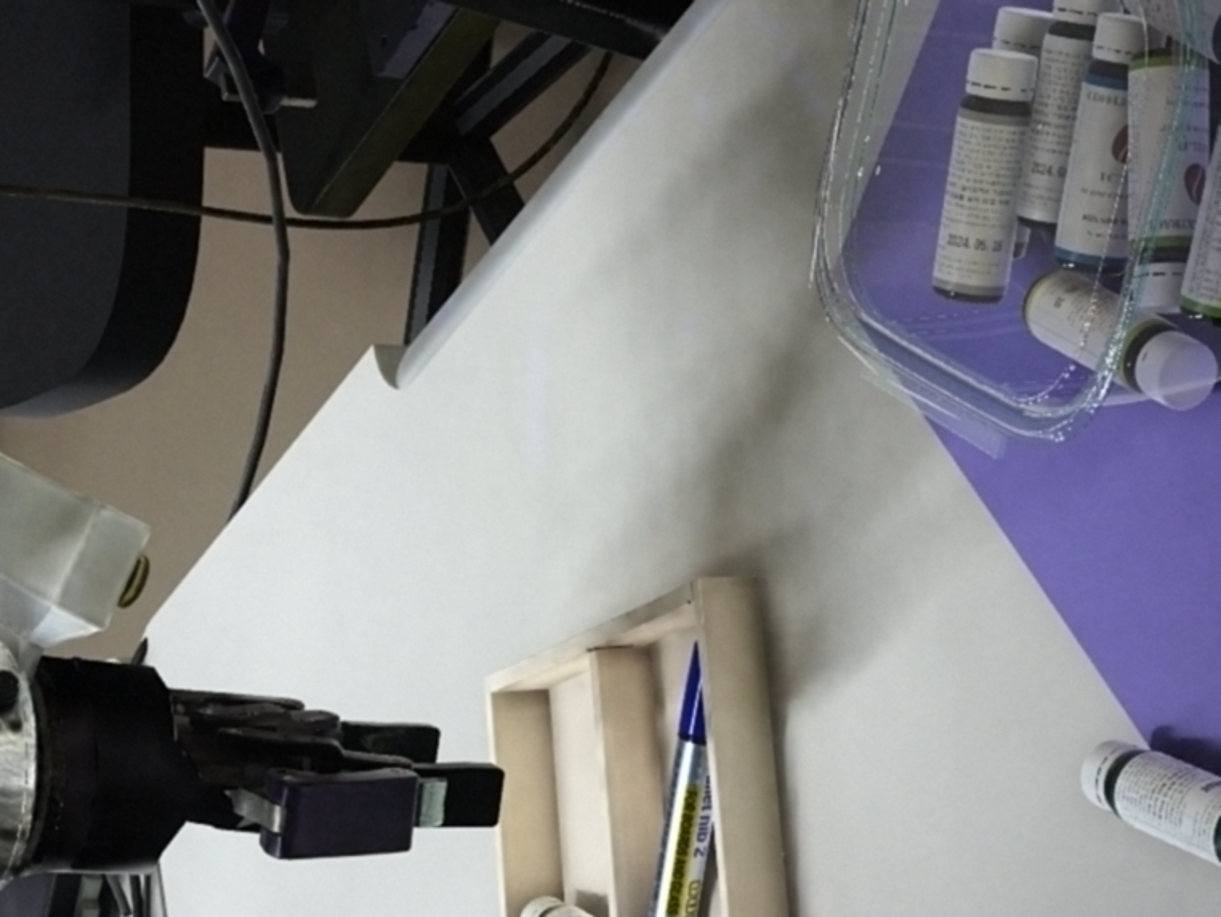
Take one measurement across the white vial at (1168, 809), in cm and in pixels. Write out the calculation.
Physical size ≈ 2.3 cm
Endpoints: (1157, 836), (1189, 765)
Apparent size = √((1189 − 1157)² + (836 − 765)²) = 78 px
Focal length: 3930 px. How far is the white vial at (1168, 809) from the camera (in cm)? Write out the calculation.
Depth = focal length × physical size / apparent size = 3930 × 2.3 / 78 = 115.9 cm
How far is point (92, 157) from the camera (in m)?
2.781
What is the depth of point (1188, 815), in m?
1.146
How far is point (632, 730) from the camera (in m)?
1.488
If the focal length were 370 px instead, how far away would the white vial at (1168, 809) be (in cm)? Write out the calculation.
Depth = focal length × physical size / apparent size = 370 × 2.3 / 78 = 10.9 cm
